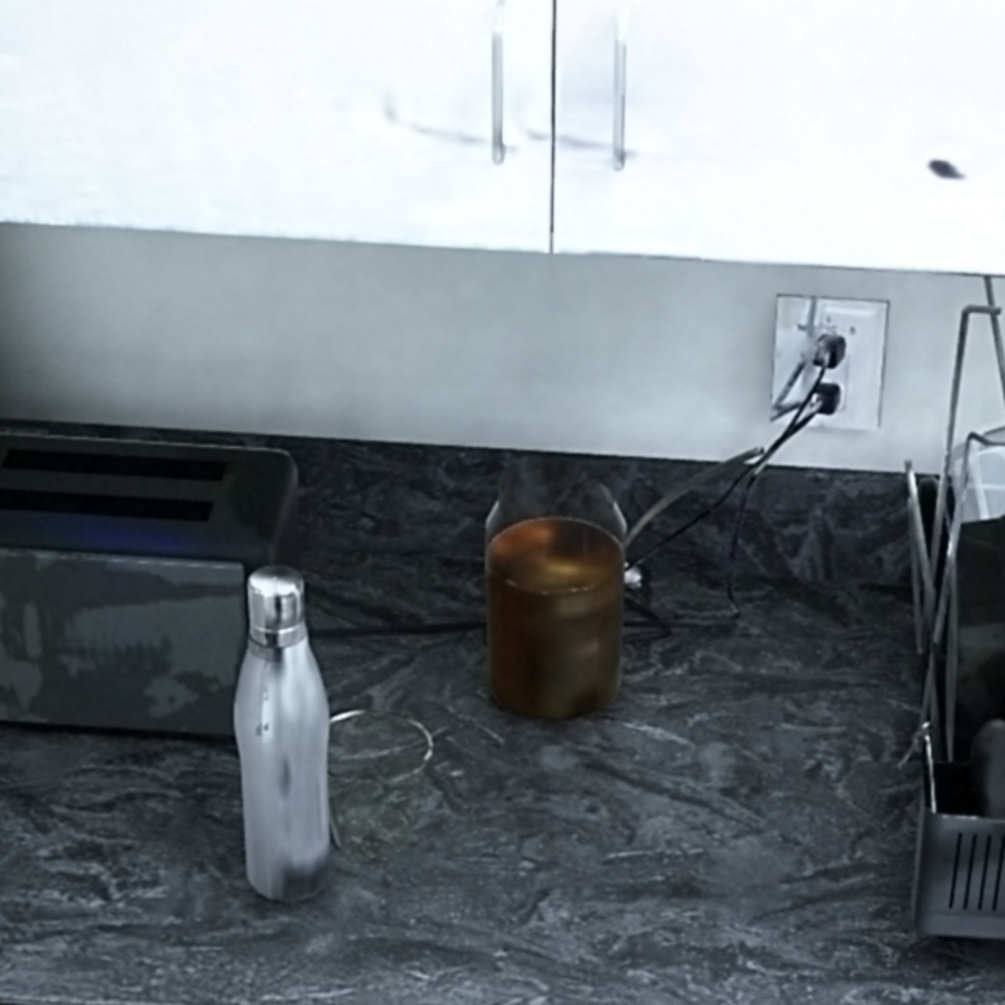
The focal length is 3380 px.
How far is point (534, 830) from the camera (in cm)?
252.9
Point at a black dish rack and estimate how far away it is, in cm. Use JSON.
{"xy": [939, 625], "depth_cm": 244.8}
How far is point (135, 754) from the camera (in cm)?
259.5
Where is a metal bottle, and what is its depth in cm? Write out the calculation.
Location: (293, 802)
Edge pixels: (235, 734), (328, 733)
Apparent size = sqrt((328 - 235)^2 + (734 - 733)^2) = 93 px
Real size: about 6.5 cm
Distance = focal length * real size / apparent size = 3380 * 6.5 / 93 = 236.2 cm
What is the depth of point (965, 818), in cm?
229.0
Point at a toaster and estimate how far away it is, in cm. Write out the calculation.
Location: (45, 600)
Edge pixels: (97, 728), (114, 440)
Apparent size = sqrt((114 - 97)^2 + (728 - 440)^2) = 289 px
Real size: about 22.3 cm
Distance = focal length * real size / apparent size = 3380 * 22.3 / 289 = 260.8 cm
